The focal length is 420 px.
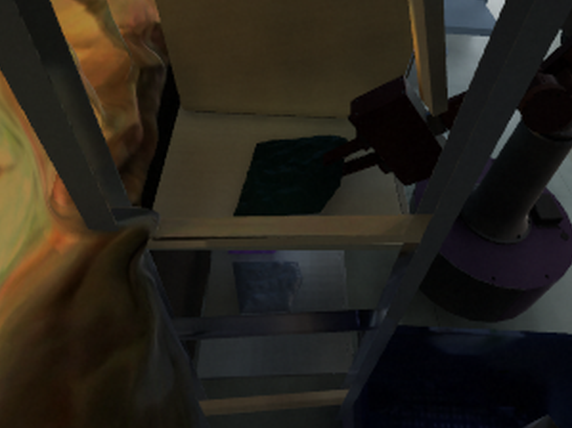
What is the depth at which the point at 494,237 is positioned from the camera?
1315mm

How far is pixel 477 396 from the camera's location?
1325 millimetres

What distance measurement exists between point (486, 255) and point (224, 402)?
86.4cm

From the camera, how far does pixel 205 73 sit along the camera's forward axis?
27.04 inches

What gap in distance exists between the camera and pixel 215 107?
2.492 ft

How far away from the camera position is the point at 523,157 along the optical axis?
1.085 m

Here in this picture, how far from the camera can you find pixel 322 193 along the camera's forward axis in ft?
2.028

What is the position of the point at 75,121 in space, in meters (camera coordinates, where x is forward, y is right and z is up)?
(0.408, -0.192, 0.091)

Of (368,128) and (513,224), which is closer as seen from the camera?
(368,128)

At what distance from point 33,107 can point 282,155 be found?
0.387 meters

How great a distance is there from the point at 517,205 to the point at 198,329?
0.982 m

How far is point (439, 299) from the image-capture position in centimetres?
143.6

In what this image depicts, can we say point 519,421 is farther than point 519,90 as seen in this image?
Yes

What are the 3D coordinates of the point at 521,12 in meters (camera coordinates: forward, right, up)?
(0.307, 0.196, 0.169)

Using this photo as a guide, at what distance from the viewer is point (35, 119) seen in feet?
1.165

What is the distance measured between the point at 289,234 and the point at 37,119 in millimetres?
280

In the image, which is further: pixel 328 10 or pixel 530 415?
pixel 530 415
